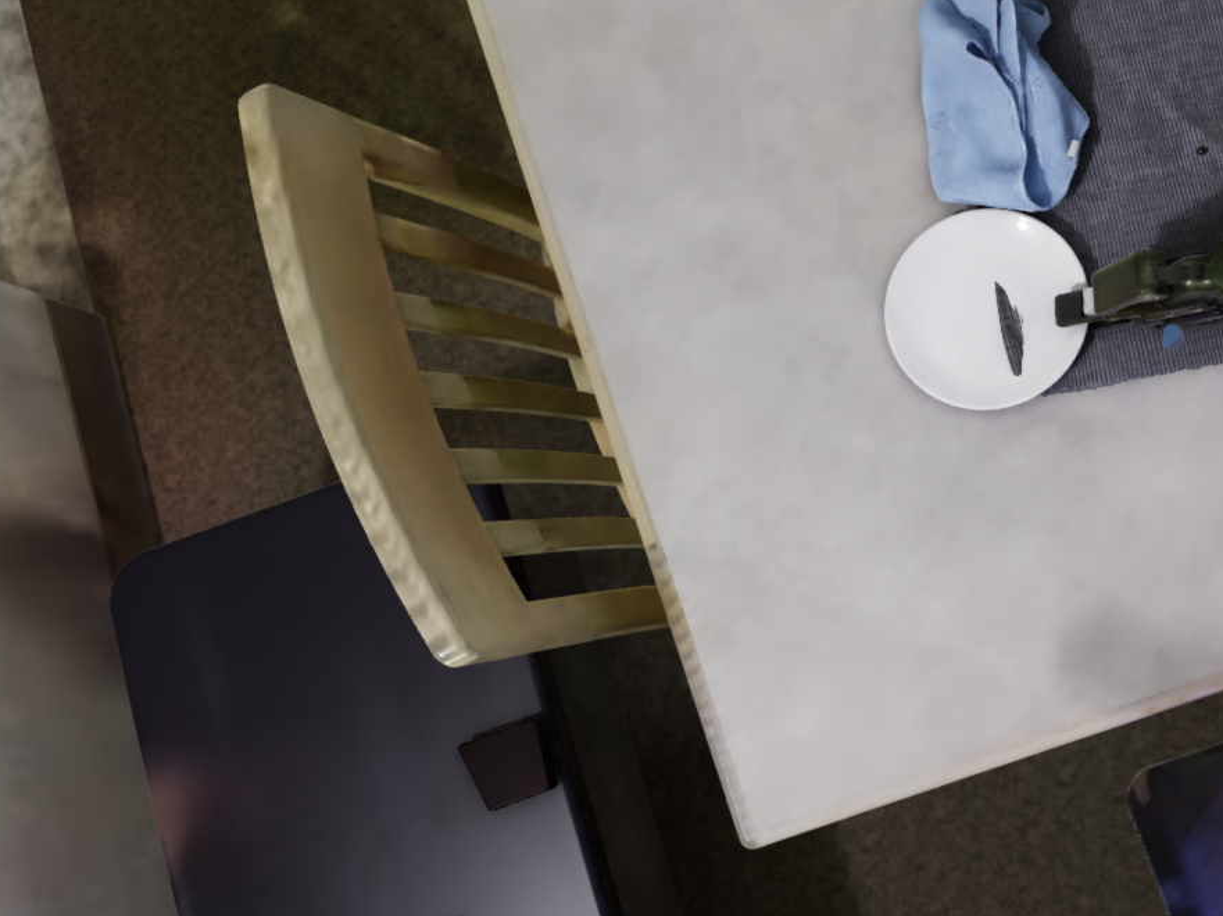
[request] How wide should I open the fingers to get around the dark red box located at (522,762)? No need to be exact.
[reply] 8 cm
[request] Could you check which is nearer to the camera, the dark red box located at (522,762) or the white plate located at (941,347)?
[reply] The white plate
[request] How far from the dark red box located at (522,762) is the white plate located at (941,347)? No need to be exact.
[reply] 59 cm
